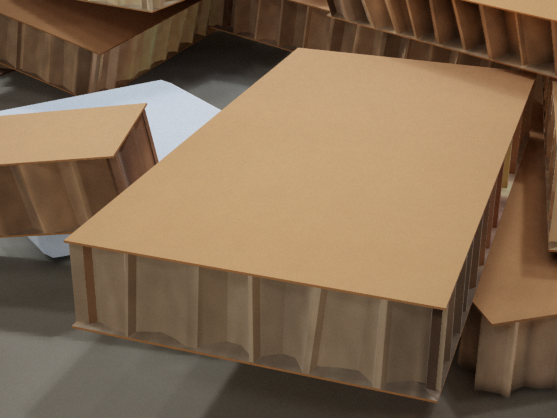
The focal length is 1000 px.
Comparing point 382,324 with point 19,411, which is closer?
point 382,324

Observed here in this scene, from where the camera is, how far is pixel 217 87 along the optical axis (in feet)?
1.670

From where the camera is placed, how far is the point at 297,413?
264 millimetres

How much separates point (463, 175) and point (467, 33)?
113mm

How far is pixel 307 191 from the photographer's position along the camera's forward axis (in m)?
0.269

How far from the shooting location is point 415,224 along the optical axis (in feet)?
0.825

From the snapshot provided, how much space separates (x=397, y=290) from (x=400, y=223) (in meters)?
0.035

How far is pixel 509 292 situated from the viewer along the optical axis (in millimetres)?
272

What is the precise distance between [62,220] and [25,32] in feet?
0.641

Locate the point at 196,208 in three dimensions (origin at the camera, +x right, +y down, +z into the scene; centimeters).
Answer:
(-2.1, 0.0, 25.9)

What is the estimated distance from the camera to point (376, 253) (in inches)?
9.33

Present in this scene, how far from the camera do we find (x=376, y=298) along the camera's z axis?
222 millimetres

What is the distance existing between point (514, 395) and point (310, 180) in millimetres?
81

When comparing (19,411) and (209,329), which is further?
(19,411)

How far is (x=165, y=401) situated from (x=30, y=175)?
0.260 ft

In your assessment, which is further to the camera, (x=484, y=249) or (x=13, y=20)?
(x=13, y=20)

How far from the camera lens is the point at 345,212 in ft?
0.845

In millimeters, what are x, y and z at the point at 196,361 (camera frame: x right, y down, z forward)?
(-24, 44, 286)

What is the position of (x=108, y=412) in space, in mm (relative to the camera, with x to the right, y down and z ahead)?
(-45, 54, 265)

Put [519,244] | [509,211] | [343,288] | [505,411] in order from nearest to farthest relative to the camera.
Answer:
[343,288], [505,411], [519,244], [509,211]

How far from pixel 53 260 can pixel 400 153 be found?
0.127m

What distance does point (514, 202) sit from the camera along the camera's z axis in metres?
0.325

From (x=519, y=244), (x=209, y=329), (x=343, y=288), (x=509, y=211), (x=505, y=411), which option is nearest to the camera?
(x=343, y=288)
